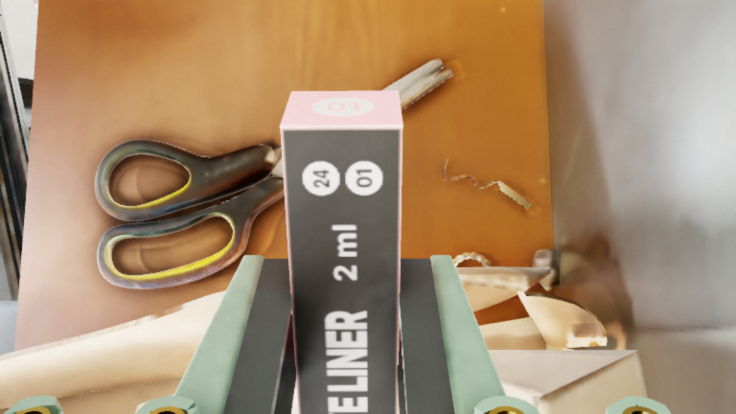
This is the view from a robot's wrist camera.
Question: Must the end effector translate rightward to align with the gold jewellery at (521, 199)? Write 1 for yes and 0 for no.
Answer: 1

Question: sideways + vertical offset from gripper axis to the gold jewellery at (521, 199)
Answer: 0.085m to the right, 0.069m down

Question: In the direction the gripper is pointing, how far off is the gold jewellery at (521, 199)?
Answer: Around 0.198m

